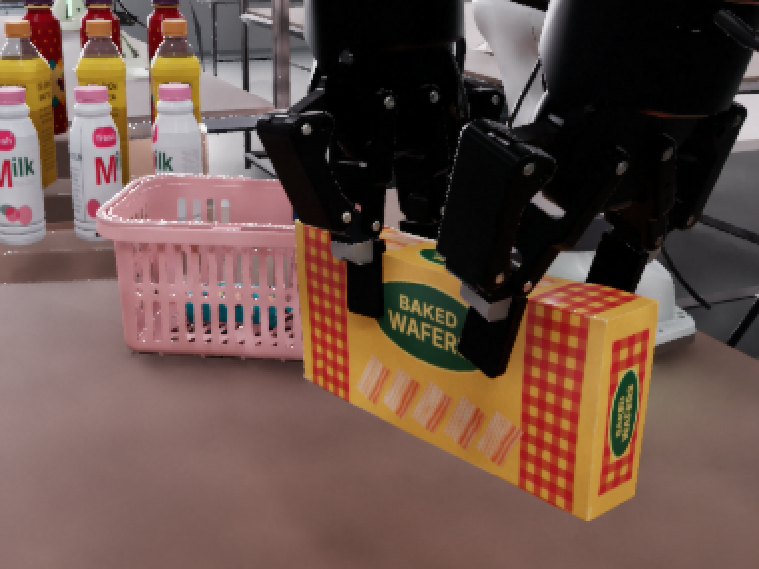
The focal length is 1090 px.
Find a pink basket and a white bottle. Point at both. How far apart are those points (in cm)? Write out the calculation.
Pink basket: pixel (261, 229), depth: about 105.2 cm
White bottle: pixel (22, 168), depth: about 132.0 cm
Gap in the image plane: about 32.7 cm
Depth gap = 132.0 - 105.2 = 26.8 cm
Total distance = sqrt(gap in the image plane^2 + depth gap^2) = sqrt(32.7^2 + 26.8^2) = 42.3 cm
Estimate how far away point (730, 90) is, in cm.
37.9
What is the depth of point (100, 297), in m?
1.300
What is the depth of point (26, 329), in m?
1.201
